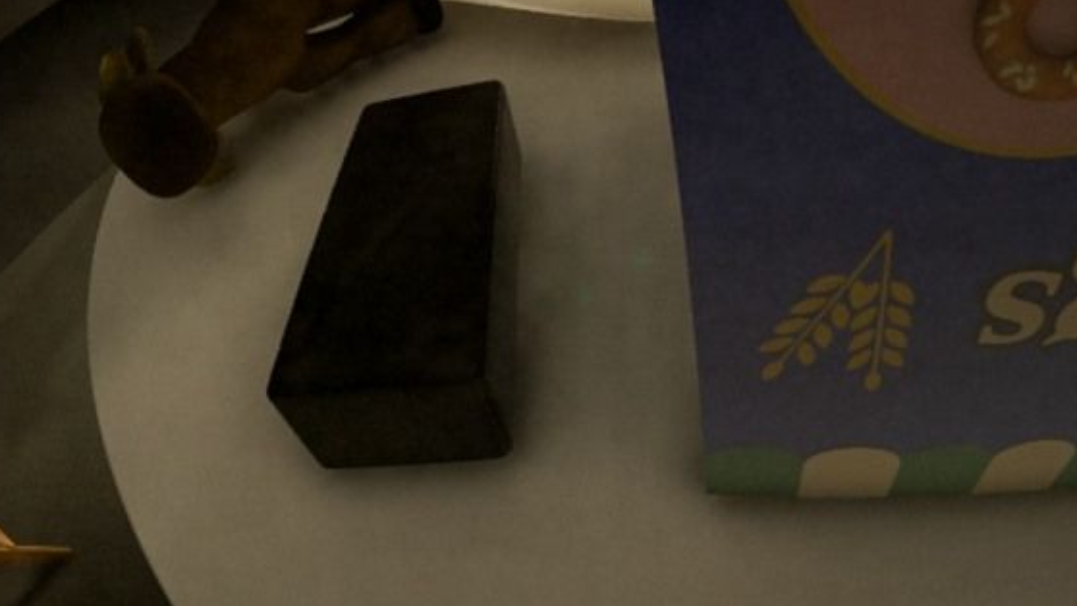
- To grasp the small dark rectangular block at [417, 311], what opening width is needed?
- 5.7 centimetres
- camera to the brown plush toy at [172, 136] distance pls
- 20.3 centimetres
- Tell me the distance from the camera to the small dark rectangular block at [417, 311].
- 15.2 centimetres
